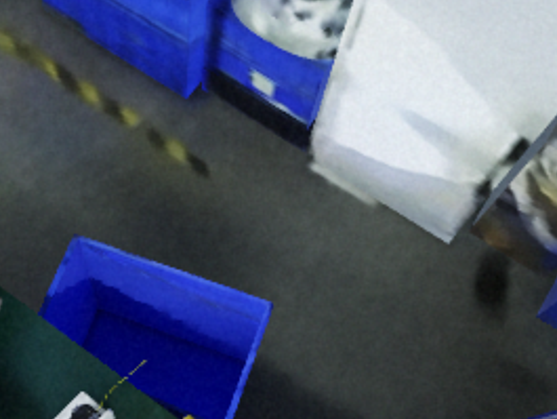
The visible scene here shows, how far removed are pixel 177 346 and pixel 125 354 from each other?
0.506ft

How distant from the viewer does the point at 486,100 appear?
2054 mm

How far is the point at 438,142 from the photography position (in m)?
2.304

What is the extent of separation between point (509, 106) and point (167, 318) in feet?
3.458

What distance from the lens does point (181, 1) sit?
2.342 m

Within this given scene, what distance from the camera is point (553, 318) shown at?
2.607m

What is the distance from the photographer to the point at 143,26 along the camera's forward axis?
101.53 inches

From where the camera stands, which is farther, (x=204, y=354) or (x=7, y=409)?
(x=204, y=354)

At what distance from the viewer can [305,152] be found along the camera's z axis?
2.766m

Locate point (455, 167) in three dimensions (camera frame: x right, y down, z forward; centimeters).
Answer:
(47.6, -11.5, 235.6)

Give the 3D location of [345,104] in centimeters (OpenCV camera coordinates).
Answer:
(18.7, -29.6, 240.7)

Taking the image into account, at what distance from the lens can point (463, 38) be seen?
1.928 metres

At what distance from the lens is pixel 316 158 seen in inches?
108.67

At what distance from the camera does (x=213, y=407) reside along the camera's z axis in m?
2.423

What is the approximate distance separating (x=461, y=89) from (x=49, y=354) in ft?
3.724

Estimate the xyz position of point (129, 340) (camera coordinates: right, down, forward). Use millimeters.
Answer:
(-436, 381, 2467)

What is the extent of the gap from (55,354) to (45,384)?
0.203ft

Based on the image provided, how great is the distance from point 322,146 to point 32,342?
4.084ft

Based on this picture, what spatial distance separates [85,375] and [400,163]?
3.885 feet
